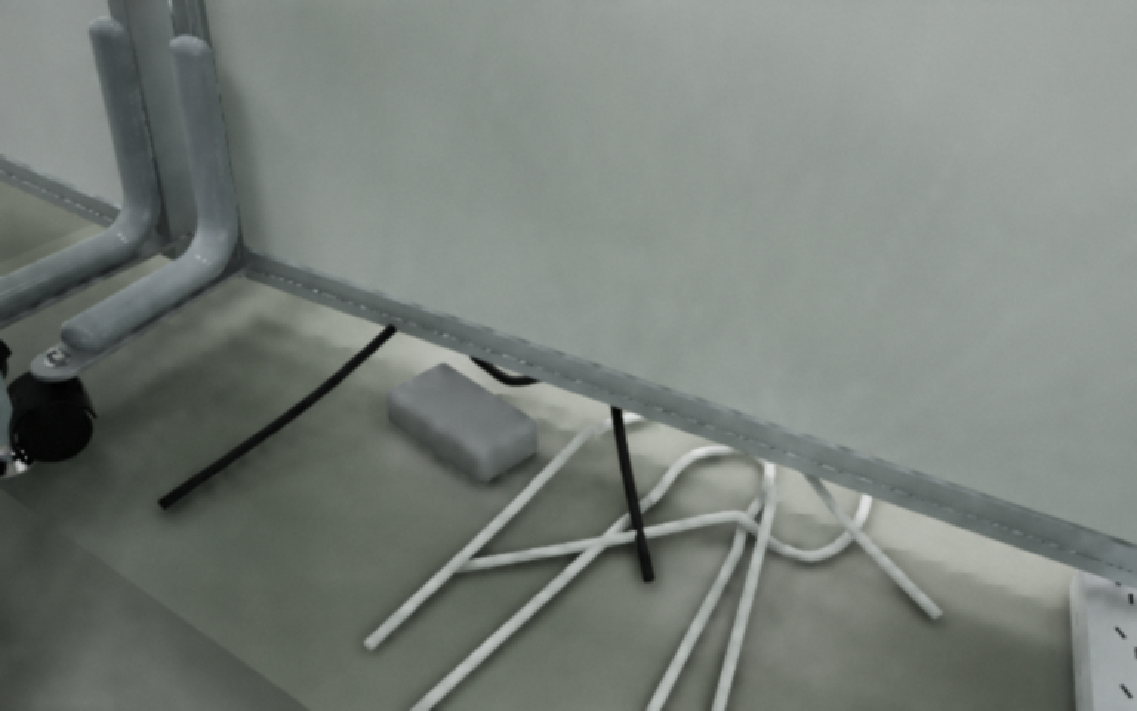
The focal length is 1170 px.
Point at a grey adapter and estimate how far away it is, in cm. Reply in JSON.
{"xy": [430, 402], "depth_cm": 86.3}
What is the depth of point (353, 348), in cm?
97.5
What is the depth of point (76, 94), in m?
0.978
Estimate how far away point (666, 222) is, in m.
0.733
